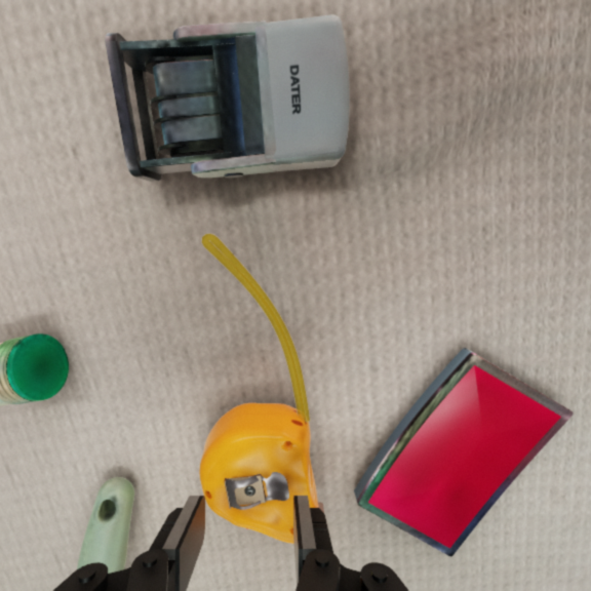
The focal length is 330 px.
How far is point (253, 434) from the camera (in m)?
0.175
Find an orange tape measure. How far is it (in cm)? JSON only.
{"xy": [246, 461], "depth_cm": 17.4}
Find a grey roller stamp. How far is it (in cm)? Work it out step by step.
Position in the image: (279, 102)
Edge pixels: (116, 108), (349, 91)
Apparent size = sqrt((349 - 116)^2 + (108 - 91)^2) = 234 px
True size: about 10.4 cm
Depth = focal length * true size / apparent size = 330 * 10.4 / 234 = 14.7 cm
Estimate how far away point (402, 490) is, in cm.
20.5
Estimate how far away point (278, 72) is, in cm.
14.5
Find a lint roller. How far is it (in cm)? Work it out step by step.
Position in the image: (116, 517)
Edge pixels: (88, 521), (130, 528)
Apparent size = sqrt((130 - 88)^2 + (528 - 521)^2) = 43 px
True size: about 2.6 cm
Depth = focal length * true size / apparent size = 330 * 2.6 / 43 = 20.0 cm
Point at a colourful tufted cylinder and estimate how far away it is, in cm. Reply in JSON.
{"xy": [13, 381], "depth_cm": 16.6}
